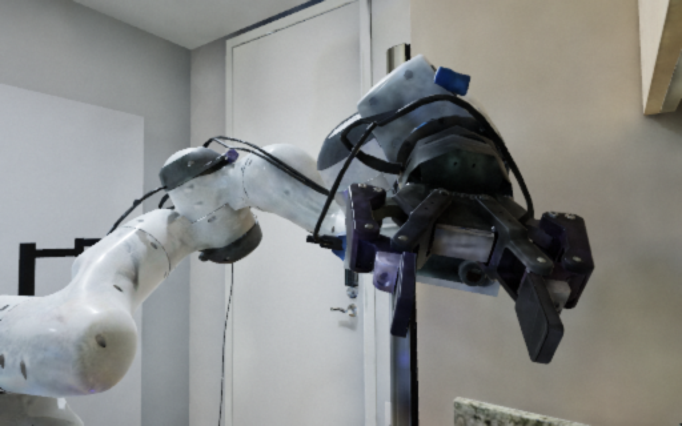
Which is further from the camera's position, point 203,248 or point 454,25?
point 454,25

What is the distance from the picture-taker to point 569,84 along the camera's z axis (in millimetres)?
675

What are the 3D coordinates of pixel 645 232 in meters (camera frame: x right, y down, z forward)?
(0.456, 0.029, 0.613)

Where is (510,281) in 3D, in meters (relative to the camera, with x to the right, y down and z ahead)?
(0.090, 0.036, 0.218)

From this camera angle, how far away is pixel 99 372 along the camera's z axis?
1.442 feet

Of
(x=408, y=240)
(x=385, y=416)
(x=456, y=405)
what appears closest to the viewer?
(x=408, y=240)

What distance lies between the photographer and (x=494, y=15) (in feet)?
2.447

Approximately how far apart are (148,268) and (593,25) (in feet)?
2.599

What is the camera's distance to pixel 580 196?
2.173ft

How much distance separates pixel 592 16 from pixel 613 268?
1.324 feet

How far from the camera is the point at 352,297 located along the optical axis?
198.4 centimetres

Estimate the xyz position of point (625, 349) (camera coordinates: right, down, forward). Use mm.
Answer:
(433, 208, 623)

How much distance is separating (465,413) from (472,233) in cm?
63.9

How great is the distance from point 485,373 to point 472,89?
0.521 metres

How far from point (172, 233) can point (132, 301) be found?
0.141 metres

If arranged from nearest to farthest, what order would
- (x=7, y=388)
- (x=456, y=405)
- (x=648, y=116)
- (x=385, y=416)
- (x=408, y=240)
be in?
(x=408, y=240) < (x=7, y=388) < (x=648, y=116) < (x=456, y=405) < (x=385, y=416)

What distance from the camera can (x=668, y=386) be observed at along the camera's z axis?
59.4 centimetres

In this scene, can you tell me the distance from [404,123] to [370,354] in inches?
69.44

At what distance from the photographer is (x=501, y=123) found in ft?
2.408

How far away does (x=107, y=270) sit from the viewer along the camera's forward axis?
0.546 meters

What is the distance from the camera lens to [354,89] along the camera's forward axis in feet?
6.641

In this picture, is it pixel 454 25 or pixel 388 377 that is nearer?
pixel 454 25

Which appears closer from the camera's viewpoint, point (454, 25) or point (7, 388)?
point (7, 388)
